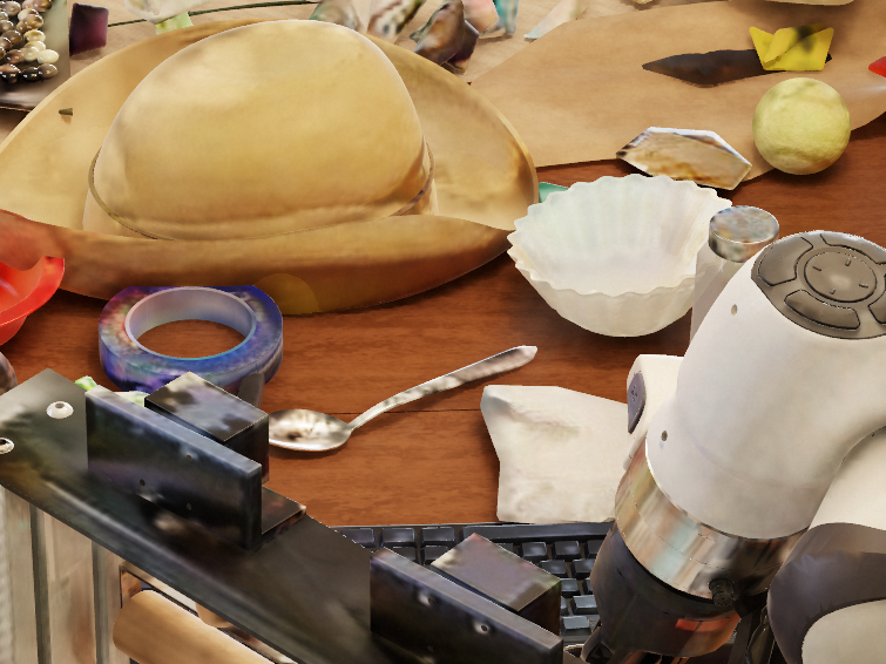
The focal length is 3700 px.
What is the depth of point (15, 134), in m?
2.470
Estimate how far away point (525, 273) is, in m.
2.306
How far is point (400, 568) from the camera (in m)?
1.647
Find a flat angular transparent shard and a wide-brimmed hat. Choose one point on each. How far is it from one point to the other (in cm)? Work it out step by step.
Flat angular transparent shard: pixel (657, 156), depth ≈ 246.7 cm
Wide-brimmed hat: pixel (353, 126), depth ≈ 230.4 cm
Gap in the image plane ≈ 20.6 cm
Depth gap = 246.7 - 230.4 = 16.3 cm
Straight-line distance = √(gap in the image plane² + depth gap²) = √(20.6² + 16.3²) = 26.3 cm
